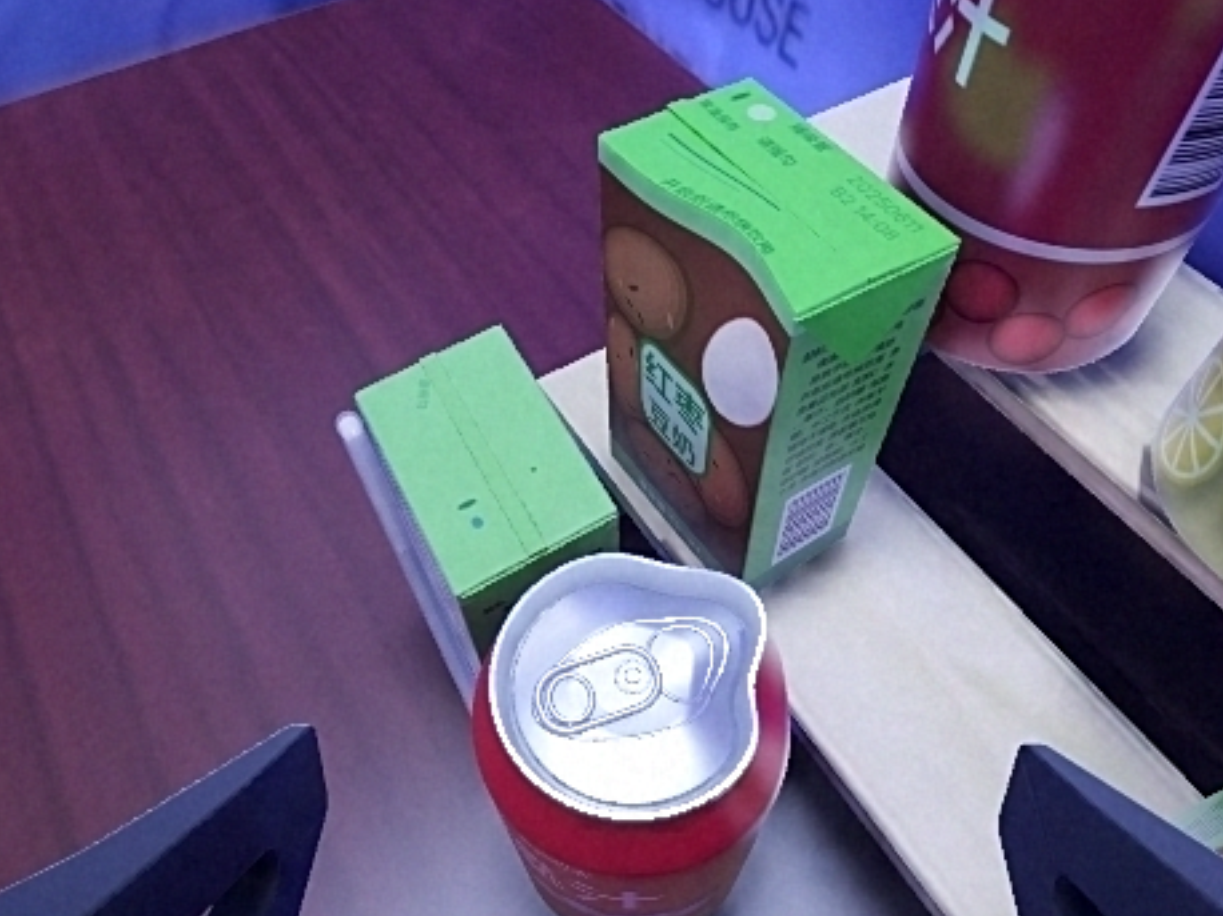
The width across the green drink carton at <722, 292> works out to 0.07 m.
